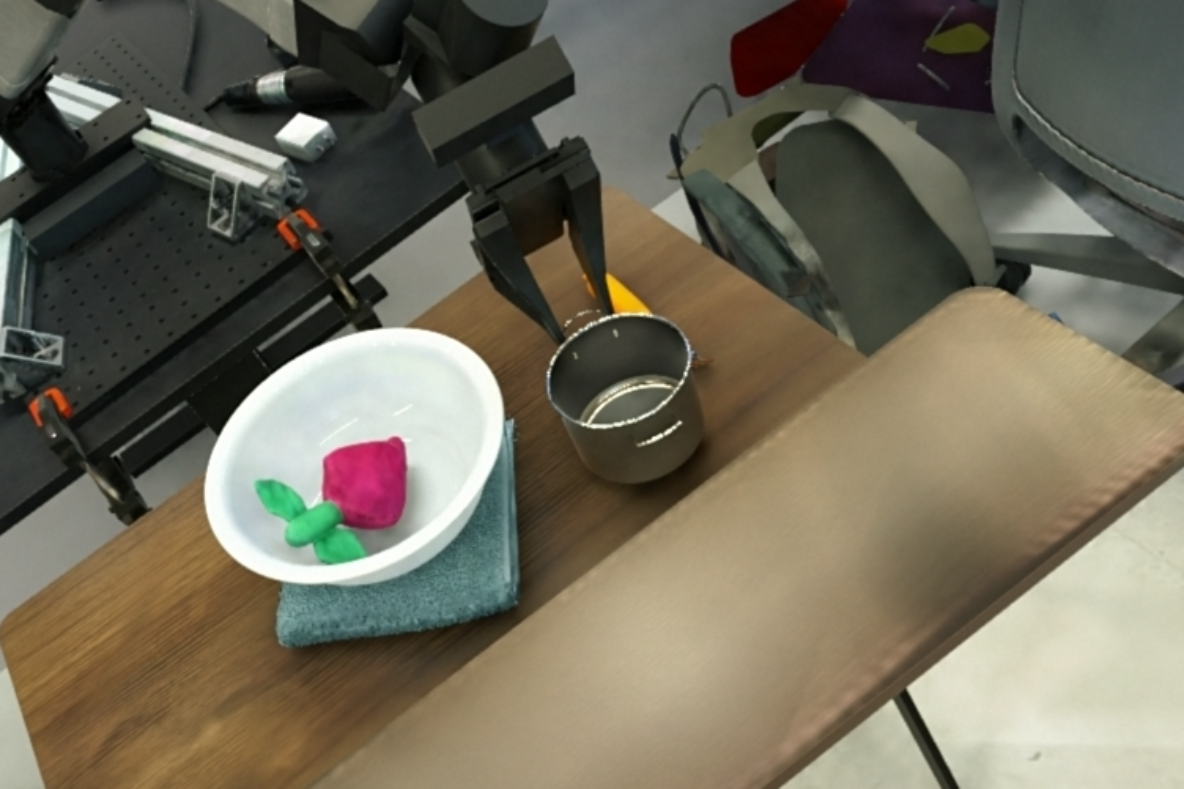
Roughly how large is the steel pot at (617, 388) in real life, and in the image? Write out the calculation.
True size ≈ 11.2 cm
Edges: (607, 316), (641, 481)
Size in the image = sqrt((641 - 607)^2 + (481 - 316)^2) = 168 px
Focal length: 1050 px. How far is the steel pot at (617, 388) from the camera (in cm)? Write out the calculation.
Distance from the camera = focal length * true size / size in the image = 1050 * 11.2 / 168 = 70.0 cm
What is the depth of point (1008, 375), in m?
0.509
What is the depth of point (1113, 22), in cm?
92.6
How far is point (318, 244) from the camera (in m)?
0.853
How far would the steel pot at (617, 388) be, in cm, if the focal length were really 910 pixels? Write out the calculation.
Distance from the camera = focal length * true size / size in the image = 910 * 11.2 / 168 = 60.7 cm
